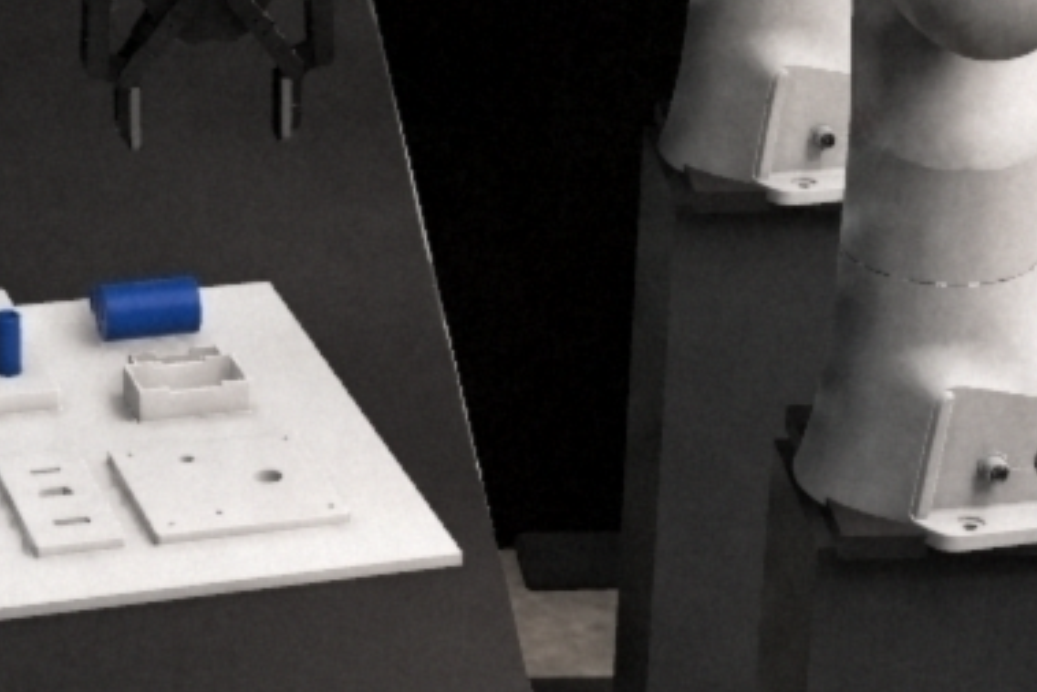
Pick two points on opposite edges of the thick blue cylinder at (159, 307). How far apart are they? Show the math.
Physical size ≈ 6.3 cm
Endpoints: (95, 314), (201, 304)
Size in pixels = sqrt((201 - 95)^2 + (314 - 304)^2) = 106 px
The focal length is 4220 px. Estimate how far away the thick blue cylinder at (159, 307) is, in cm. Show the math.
Depth = focal length * physical size / size in pixels = 4220 * 6.3 / 106 = 250.8 cm
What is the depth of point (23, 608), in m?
2.208
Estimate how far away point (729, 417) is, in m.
2.834
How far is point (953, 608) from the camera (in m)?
2.345
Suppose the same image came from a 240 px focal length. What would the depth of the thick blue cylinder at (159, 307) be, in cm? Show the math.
Depth = focal length * physical size / size in pixels = 240 * 6.3 / 106 = 14.3 cm
